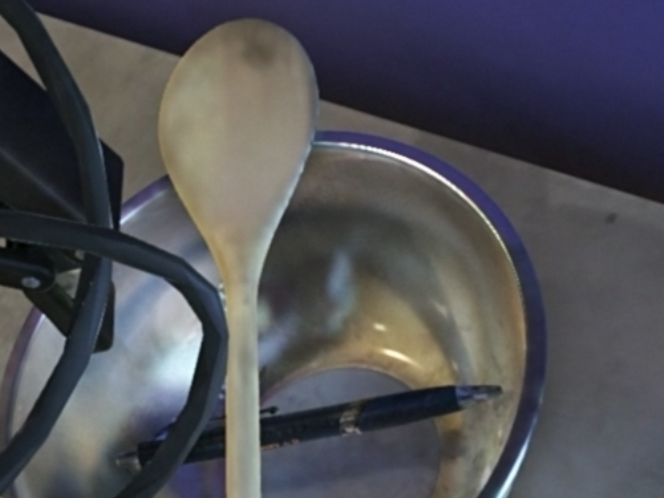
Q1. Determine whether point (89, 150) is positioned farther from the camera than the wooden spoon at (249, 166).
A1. no

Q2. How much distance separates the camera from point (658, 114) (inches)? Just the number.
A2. 27.2

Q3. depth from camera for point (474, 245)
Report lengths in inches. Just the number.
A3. 25.5

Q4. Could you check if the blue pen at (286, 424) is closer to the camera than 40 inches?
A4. yes

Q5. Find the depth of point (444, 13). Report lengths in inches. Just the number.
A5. 27.7

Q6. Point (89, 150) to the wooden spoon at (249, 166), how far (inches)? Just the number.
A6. 12.6

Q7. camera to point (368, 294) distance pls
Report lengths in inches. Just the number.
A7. 27.5

